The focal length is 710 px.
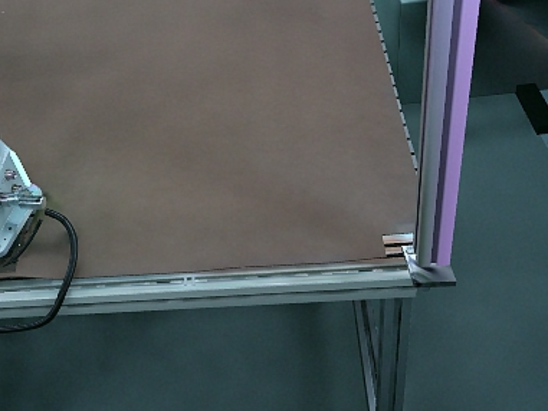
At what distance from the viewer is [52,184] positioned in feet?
3.79

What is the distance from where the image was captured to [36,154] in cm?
122.4

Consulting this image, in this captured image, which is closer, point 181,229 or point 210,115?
point 181,229

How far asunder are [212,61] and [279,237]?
1.741 ft

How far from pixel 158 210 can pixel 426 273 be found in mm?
409

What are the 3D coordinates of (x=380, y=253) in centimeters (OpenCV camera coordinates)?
(14.4, 6.6, 98.4)

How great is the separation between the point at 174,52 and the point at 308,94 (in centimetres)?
33.0

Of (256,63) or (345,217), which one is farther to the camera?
(256,63)

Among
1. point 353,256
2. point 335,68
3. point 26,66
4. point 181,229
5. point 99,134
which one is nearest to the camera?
point 353,256

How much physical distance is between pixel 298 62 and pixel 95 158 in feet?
1.44

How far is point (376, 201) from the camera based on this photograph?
1063 mm

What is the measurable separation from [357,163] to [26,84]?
2.349 feet

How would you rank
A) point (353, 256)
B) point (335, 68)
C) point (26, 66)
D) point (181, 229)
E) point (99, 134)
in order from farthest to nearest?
point (26, 66)
point (335, 68)
point (99, 134)
point (181, 229)
point (353, 256)

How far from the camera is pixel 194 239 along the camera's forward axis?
3.385ft

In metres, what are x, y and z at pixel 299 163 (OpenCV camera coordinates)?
(0.041, -0.068, 1.146)

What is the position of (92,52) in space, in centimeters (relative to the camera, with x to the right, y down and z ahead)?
(-38.5, -32.7, 148.5)

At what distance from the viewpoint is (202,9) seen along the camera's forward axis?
158.6 centimetres

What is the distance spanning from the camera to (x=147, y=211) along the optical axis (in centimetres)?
108.5

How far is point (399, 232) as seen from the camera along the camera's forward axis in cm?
101.3

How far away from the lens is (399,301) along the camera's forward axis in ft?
3.48

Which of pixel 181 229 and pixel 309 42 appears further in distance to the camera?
pixel 309 42

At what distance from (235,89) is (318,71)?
0.16 meters

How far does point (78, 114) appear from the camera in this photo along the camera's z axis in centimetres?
131.0
